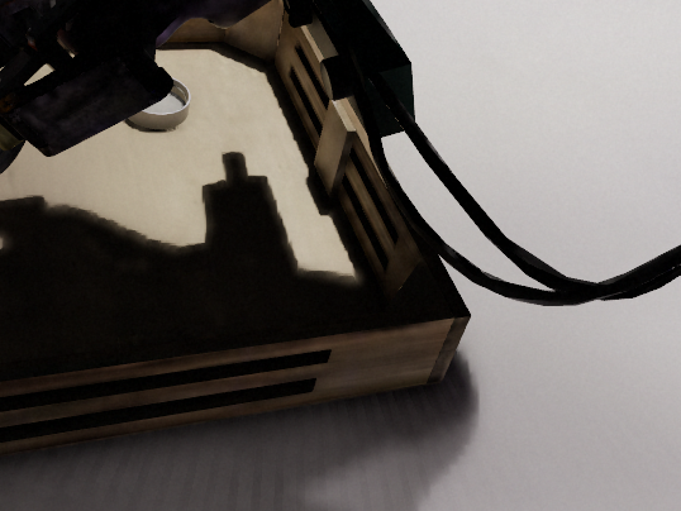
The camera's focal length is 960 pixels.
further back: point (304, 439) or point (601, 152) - point (601, 152)
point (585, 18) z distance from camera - 78 cm
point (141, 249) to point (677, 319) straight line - 30 cm
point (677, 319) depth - 54 cm
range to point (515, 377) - 49 cm
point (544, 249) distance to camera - 56 cm
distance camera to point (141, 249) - 49 cm
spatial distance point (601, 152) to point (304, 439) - 32 cm
